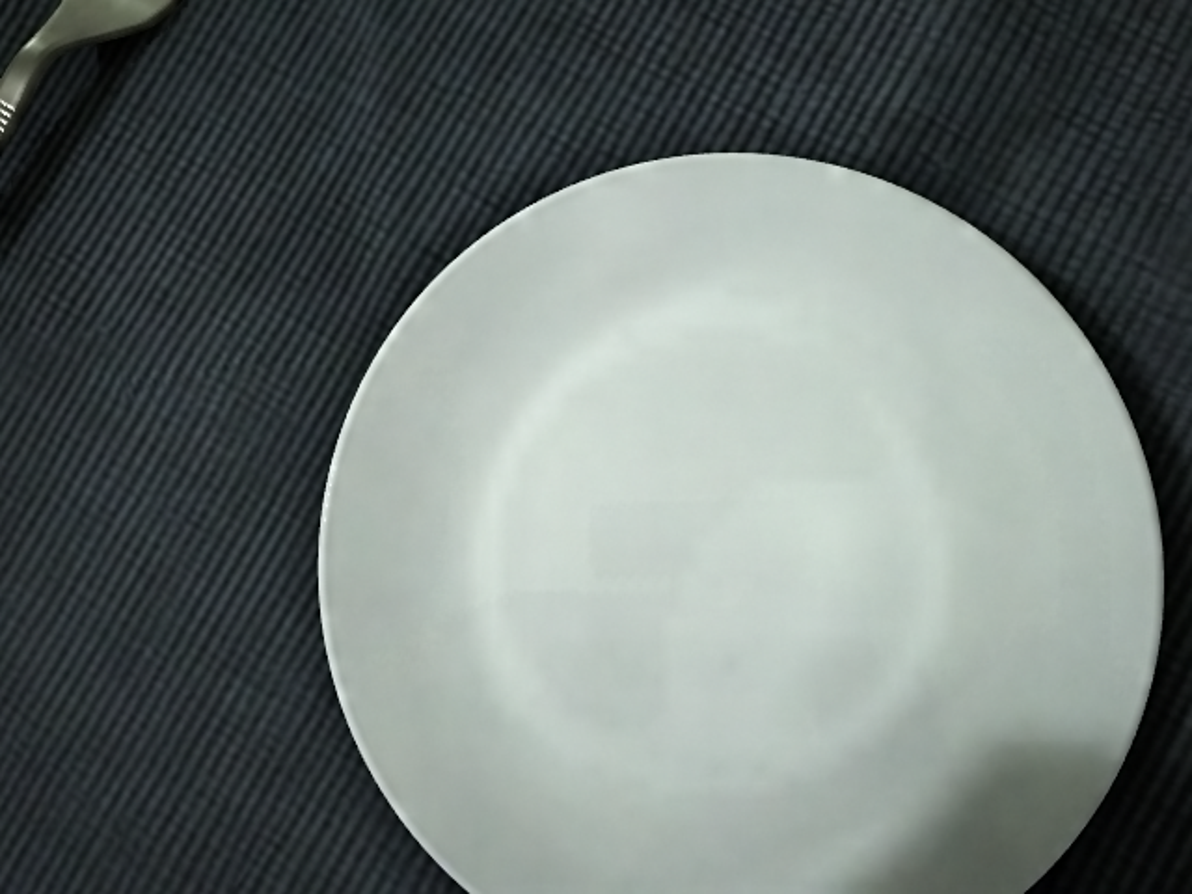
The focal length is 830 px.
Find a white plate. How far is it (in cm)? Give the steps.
Position in the image: (859, 533)
Edges: (320, 523), (1160, 523)
Size in pixels = 1160 − 320 = 840 px
Actual size ≈ 13.9 cm
Distance = focal length × actual size / size in pixels = 830 × 13.9 / 840 = 13.7 cm
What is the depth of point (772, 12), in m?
0.160
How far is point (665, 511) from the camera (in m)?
0.145
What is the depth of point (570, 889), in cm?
13.8
